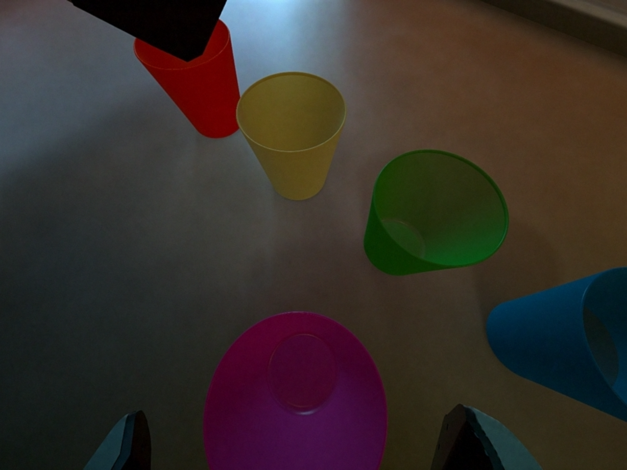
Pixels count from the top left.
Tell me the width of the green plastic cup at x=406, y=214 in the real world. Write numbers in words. Eight centimetres.
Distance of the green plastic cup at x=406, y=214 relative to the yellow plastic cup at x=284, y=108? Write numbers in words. Fifteen centimetres.
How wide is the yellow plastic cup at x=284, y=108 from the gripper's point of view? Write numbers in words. Eight centimetres.
